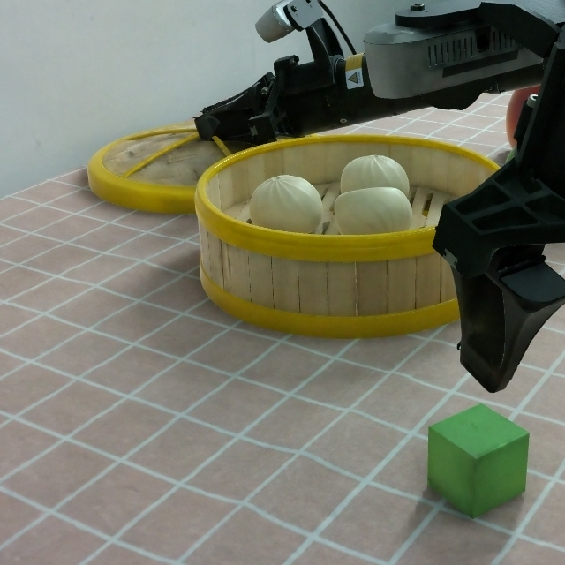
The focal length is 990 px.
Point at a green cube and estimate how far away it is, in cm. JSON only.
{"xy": [463, 462], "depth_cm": 44.9}
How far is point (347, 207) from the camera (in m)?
0.65
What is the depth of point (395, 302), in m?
0.61
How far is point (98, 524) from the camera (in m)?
0.46
